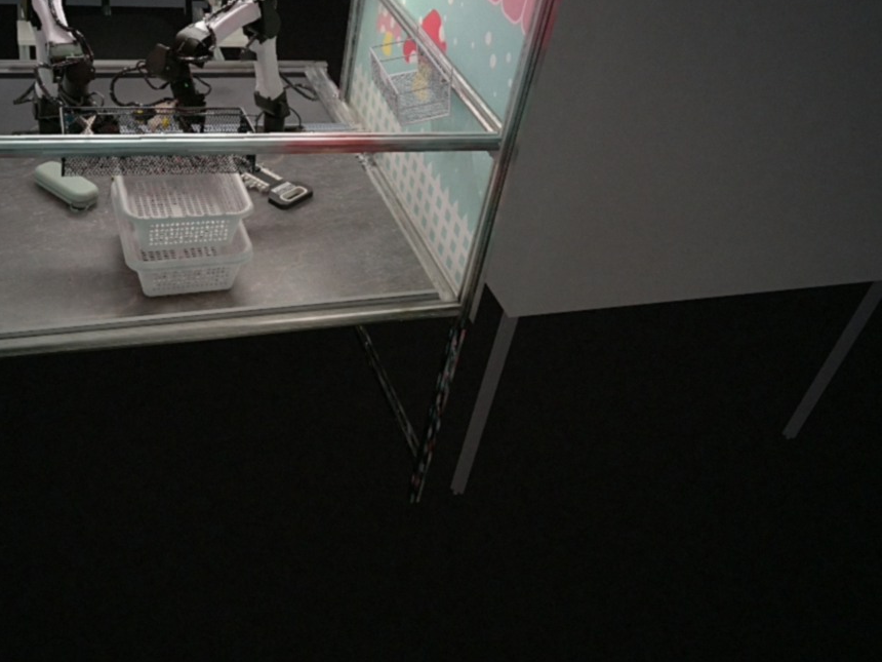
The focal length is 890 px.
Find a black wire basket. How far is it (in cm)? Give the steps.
Pixel: (249, 164)
Opposite edges: (61, 167), (255, 163)
Apparent span = √((255 − 61)² + (167 − 163)²) = 194 px
Physical span ≈ 36.9 cm
Distance from the camera = focal length × physical span / apparent span = 890 × 36.9 / 194 = 169.3 cm
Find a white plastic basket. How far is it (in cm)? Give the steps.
Pixel: (225, 217)
Opposite edges: (122, 211), (253, 209)
Apparent span = √((253 − 122)² + (211 − 209)²) = 131 px
Physical span ≈ 26.6 cm
Distance from the camera = focal length × physical span / apparent span = 890 × 26.6 / 131 = 180.7 cm
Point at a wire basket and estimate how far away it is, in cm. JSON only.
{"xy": [390, 99], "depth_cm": 211.2}
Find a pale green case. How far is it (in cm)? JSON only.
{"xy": [50, 179], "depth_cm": 219.5}
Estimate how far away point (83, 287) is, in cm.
194.8
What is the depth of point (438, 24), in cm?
220.5
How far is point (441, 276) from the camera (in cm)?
222.2
